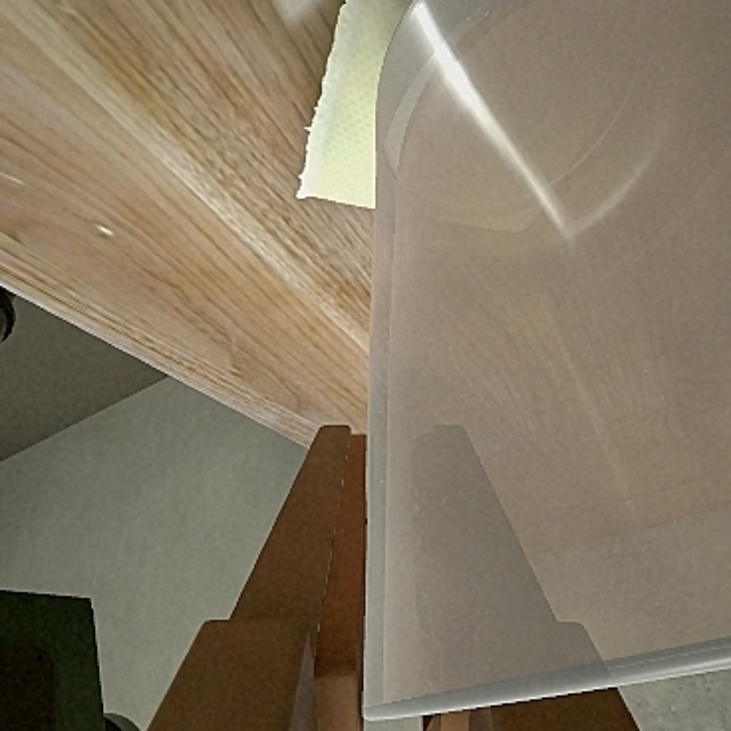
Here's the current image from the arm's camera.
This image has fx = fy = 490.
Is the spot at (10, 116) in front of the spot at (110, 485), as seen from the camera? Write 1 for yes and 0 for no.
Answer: 1
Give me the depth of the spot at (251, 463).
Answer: 1352 millimetres.
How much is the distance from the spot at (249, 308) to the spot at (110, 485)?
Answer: 1636 millimetres.
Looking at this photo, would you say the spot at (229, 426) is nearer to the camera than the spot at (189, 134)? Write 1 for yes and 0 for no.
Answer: 0
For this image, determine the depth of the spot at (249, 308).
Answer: 264 millimetres.
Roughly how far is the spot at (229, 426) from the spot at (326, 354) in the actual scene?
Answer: 1236 millimetres.
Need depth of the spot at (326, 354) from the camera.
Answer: 305 millimetres.
